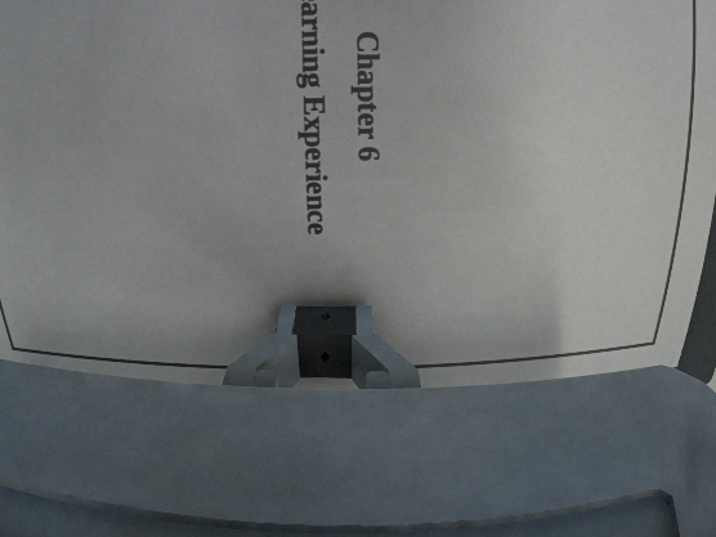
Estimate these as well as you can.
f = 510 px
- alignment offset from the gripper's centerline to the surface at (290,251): left 1.2 cm / up 2.2 cm
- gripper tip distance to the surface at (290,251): 2.6 cm
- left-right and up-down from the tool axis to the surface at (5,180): left 11.7 cm / up 4.6 cm
